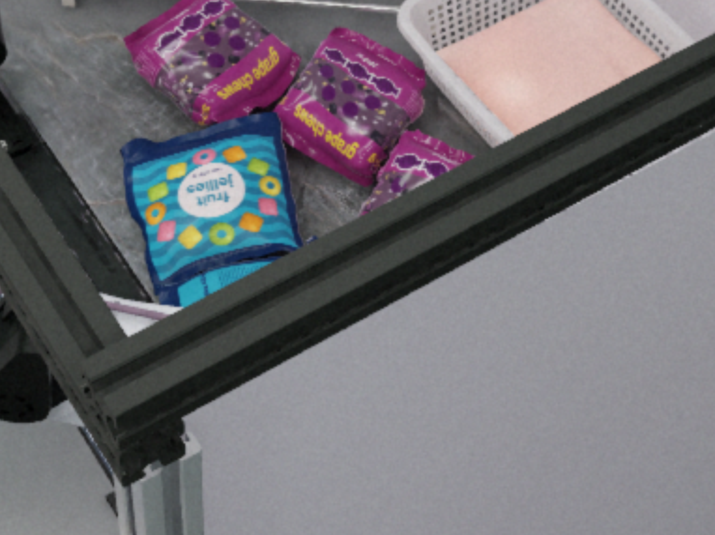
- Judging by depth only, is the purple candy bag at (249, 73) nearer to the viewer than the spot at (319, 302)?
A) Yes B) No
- B) No
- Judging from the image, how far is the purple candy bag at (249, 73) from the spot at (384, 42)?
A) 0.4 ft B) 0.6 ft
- B) 0.6 ft
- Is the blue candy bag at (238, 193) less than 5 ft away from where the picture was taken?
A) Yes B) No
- B) No
